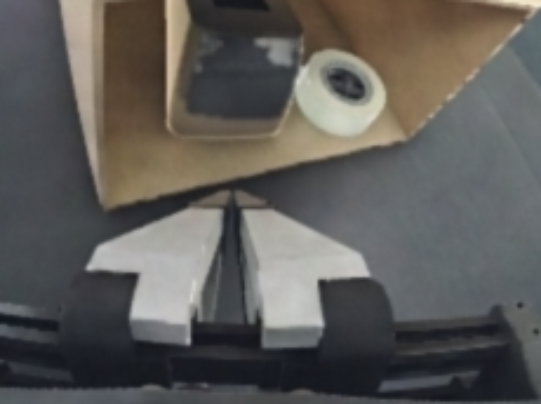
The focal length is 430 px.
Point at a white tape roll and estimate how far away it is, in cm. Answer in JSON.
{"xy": [339, 78], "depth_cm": 24.6}
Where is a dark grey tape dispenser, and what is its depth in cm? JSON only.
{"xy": [219, 57], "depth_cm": 17.5}
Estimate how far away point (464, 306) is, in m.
0.218
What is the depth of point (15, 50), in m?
0.213
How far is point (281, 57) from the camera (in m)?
0.183
